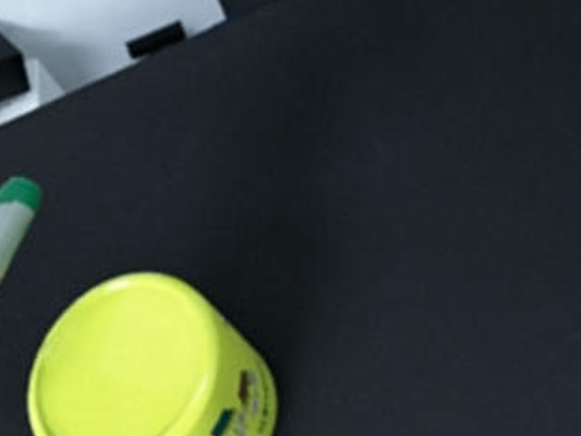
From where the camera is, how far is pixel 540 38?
383 millimetres

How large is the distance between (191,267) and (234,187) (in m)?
0.064

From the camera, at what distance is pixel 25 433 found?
12.76 inches

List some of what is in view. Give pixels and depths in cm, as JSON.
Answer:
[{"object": "yellow cup", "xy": [116, 370], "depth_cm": 22.6}, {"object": "green marker", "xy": [8, 212], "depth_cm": 21.8}]

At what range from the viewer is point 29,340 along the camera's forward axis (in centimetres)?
35.6

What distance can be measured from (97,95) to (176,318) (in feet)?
0.988

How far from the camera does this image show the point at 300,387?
0.982 feet

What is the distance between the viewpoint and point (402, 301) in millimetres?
310

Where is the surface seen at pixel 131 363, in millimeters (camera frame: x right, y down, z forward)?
(-66, 60, 226)

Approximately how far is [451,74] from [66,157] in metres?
0.304

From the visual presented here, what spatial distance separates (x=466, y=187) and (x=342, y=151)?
0.087 m

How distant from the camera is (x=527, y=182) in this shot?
0.329 metres

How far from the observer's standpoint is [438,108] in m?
0.373

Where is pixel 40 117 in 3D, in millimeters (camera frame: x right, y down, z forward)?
(-216, -87, 468)

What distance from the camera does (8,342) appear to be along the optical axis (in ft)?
1.178
